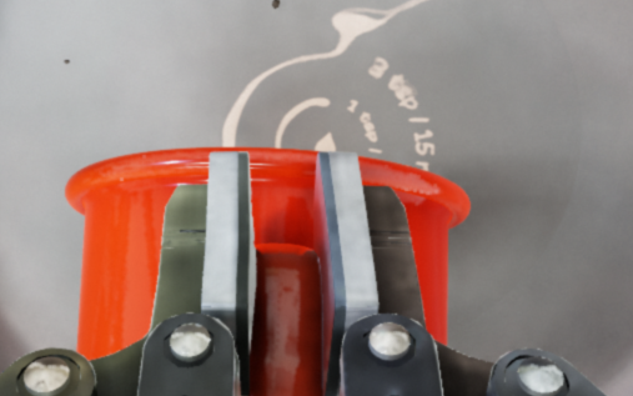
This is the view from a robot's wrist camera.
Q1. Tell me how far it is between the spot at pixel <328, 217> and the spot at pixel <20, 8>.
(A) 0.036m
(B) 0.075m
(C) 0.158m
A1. C

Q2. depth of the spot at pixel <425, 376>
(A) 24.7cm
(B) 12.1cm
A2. B

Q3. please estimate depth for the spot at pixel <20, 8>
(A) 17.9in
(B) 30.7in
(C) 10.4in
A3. C

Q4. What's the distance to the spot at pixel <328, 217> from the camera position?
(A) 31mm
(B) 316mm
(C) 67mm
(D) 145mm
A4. D

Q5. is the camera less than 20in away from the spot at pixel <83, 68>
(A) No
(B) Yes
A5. B

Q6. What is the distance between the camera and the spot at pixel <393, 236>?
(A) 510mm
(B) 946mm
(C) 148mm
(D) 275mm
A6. C

